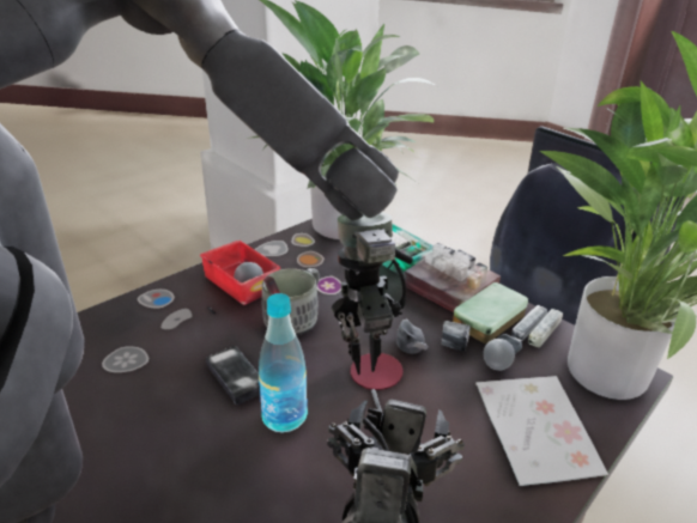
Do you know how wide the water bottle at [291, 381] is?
Looks like 64mm.
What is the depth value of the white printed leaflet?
907mm.
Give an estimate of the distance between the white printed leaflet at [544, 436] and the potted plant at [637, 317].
Close to 246mm.
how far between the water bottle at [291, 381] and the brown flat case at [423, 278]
Straight line: 438mm.
